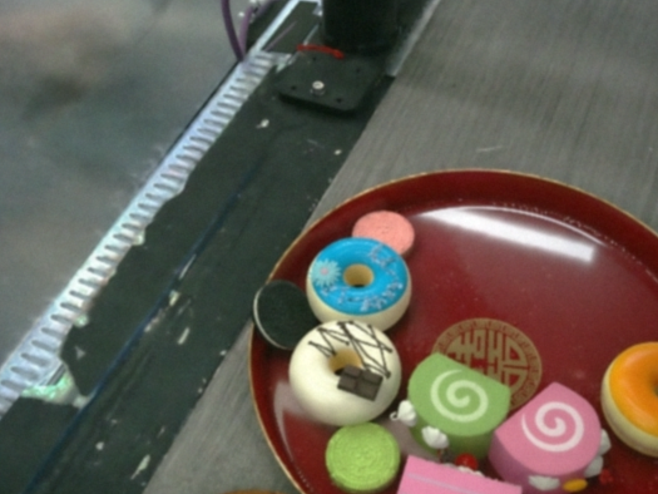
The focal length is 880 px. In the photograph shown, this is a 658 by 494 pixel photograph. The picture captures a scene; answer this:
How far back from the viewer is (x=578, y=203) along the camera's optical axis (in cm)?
62.4

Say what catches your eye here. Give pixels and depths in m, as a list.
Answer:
- pink swirl cake roll (537, 445): 0.486 m
- orange donut (646, 381): 0.509 m
- blue donut (372, 300): 0.554 m
- black sandwich cookie (287, 322): 0.559 m
- white donut (359, 346): 0.537 m
- green round cookie (365, 467): 0.508 m

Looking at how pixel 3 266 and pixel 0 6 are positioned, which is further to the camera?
pixel 0 6

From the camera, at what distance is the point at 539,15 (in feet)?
2.611

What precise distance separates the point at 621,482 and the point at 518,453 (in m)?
0.073

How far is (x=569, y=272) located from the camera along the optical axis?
0.604 m

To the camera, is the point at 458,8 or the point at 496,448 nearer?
the point at 496,448

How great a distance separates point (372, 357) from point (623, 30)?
0.430 m

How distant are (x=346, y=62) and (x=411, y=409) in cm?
34.7

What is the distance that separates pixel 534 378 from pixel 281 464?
0.173 meters

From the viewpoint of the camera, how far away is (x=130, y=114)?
2.381 ft

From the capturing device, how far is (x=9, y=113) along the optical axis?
0.731m

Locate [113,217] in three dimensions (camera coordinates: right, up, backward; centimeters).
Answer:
(-16.0, 2.2, -65.5)

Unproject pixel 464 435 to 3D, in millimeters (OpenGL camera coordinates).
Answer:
(76, -107, -491)

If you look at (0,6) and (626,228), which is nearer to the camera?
(626,228)

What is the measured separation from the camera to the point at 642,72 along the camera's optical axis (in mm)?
743

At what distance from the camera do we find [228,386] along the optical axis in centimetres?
56.2

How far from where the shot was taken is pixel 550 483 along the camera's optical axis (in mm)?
478
